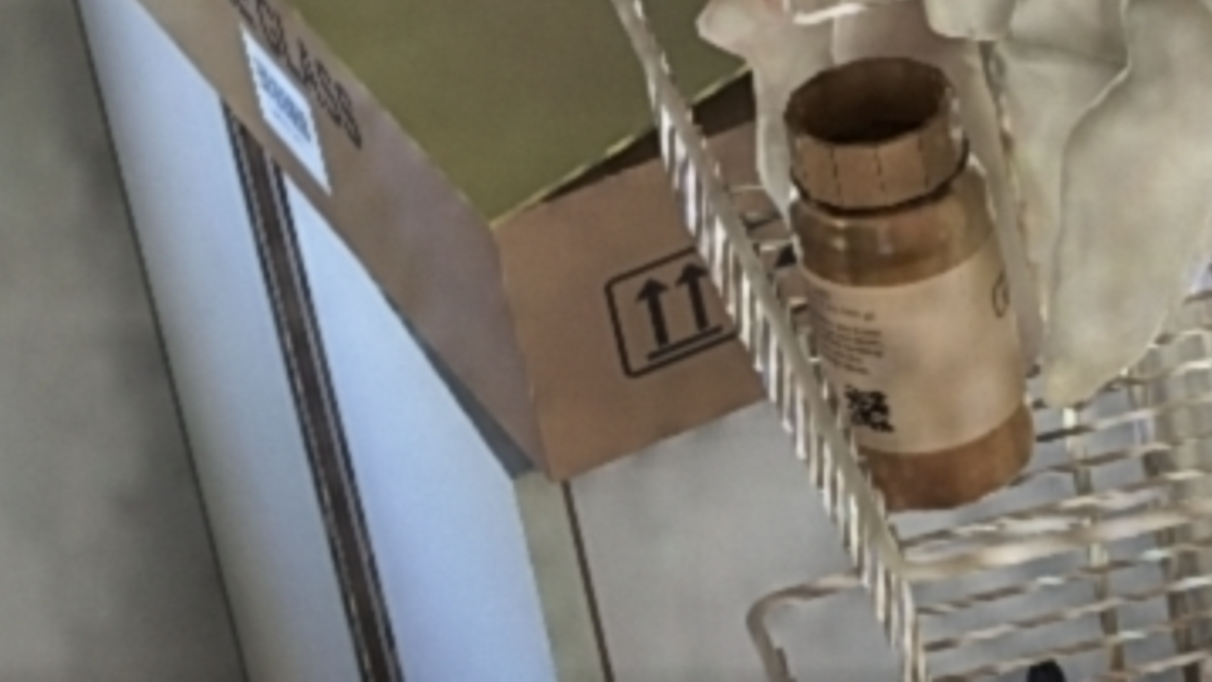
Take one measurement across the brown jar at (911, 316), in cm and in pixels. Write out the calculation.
True span ≈ 10.5 cm
Edge pixels: (858, 60), (952, 509)
Span in pixels = √((952 − 858)² + (509 − 60)²) = 459 px
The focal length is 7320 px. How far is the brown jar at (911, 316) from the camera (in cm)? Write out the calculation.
Depth = focal length × true span ÷ span in pixels = 7320 × 10.5 ÷ 459 = 167.5 cm
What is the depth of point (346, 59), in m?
2.646
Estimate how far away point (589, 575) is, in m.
2.638
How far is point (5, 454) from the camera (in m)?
3.302
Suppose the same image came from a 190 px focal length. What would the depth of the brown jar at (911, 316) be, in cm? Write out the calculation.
Depth = focal length × true span ÷ span in pixels = 190 × 10.5 ÷ 459 = 4.3 cm
